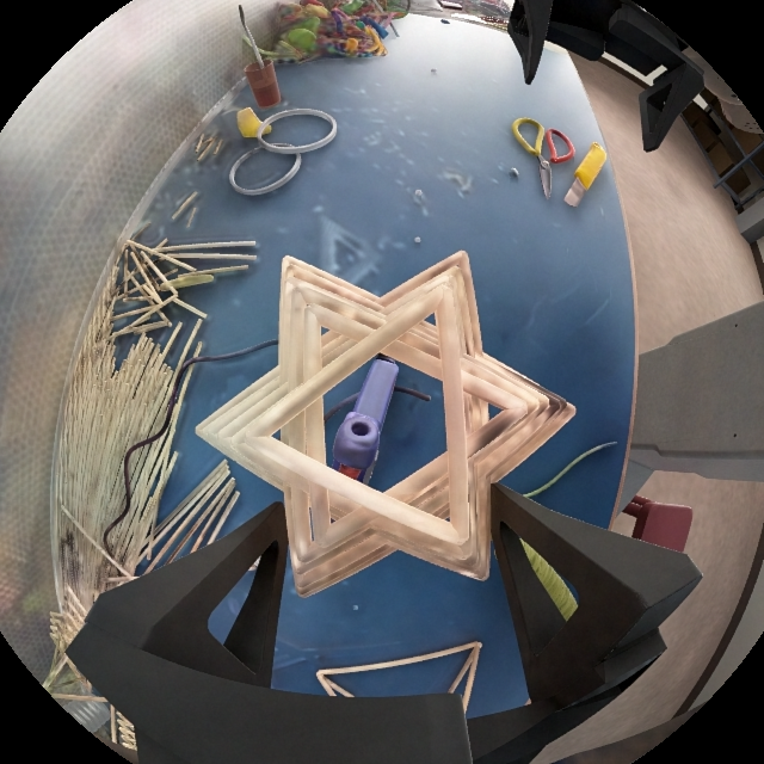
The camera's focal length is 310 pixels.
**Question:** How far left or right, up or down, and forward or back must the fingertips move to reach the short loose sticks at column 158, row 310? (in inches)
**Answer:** 8.6 to the left, 2.3 up, 6.9 forward

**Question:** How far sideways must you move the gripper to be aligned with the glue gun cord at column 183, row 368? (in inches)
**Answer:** 6.7 to the left

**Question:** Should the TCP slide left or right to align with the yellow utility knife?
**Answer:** right

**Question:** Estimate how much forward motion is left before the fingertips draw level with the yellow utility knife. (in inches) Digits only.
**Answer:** 9.5

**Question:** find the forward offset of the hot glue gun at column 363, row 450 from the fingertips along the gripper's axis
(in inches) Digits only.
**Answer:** 1.5

